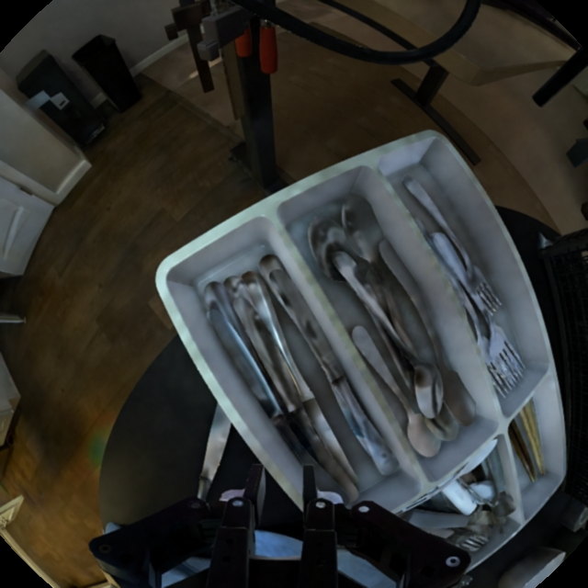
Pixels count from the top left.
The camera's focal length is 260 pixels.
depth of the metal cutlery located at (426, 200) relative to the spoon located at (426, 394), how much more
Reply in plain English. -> It's 3.8cm deeper.
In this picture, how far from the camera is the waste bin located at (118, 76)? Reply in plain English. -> 80.6cm or so.
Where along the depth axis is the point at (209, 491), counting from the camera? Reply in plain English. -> 19.9cm.
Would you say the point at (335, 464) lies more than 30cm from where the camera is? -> nope
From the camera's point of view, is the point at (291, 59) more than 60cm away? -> yep
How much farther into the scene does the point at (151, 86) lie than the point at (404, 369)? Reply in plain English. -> About 85.4cm.
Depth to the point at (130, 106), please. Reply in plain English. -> Around 104.1cm.
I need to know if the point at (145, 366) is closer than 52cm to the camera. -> nope
